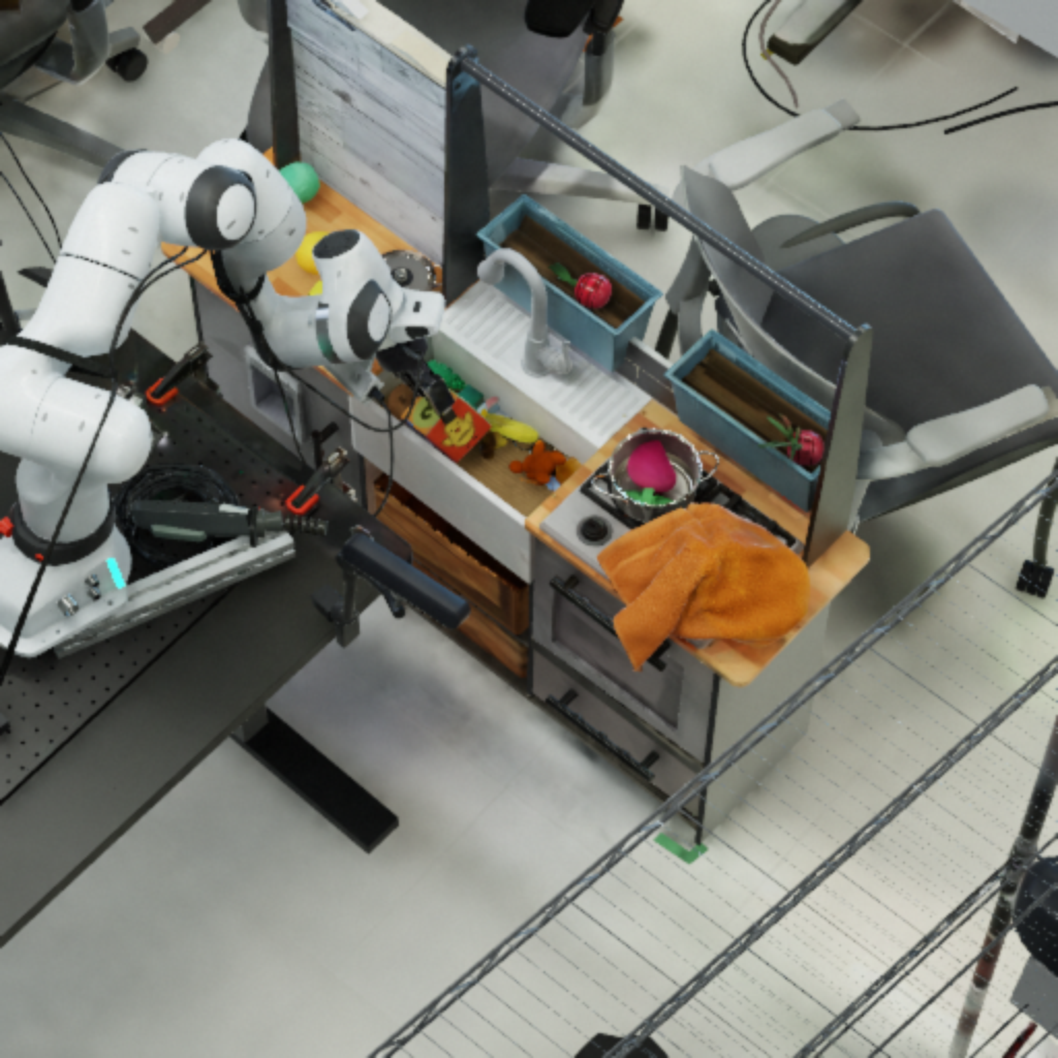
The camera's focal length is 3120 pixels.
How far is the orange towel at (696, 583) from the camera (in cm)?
422.9
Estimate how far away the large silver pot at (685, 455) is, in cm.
440.1
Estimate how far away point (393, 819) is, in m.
4.708
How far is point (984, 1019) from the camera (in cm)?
457.9
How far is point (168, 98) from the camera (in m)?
5.490
